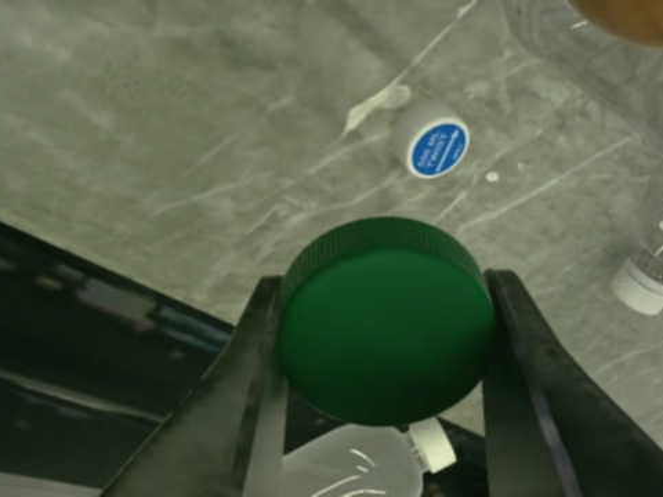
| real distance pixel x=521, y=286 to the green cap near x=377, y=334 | 29 millimeters. |
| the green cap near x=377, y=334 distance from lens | 126 millimeters. |
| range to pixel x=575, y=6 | 123 millimeters. |
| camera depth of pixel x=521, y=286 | 133 millimeters. |
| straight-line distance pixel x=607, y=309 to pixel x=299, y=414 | 215 millimeters. |
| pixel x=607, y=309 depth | 472 millimeters. |
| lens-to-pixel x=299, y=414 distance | 412 millimeters. |
